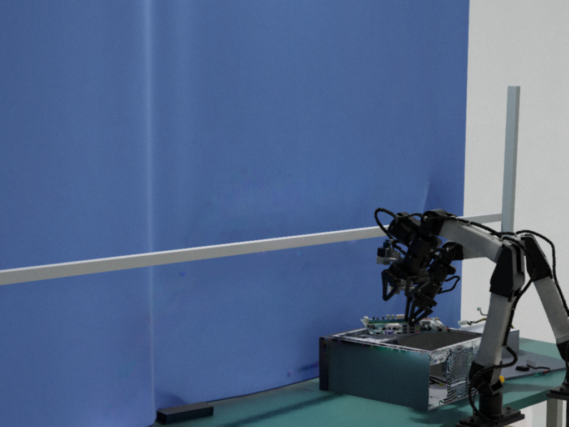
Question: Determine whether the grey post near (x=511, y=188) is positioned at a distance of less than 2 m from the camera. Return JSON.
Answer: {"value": false}

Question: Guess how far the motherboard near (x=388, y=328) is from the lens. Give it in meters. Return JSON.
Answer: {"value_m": 3.59}

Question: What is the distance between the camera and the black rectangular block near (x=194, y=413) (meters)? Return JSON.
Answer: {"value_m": 3.20}

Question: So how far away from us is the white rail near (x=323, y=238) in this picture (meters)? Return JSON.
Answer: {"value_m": 3.42}

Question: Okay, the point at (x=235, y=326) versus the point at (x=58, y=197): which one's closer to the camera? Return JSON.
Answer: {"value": "point at (x=58, y=197)"}

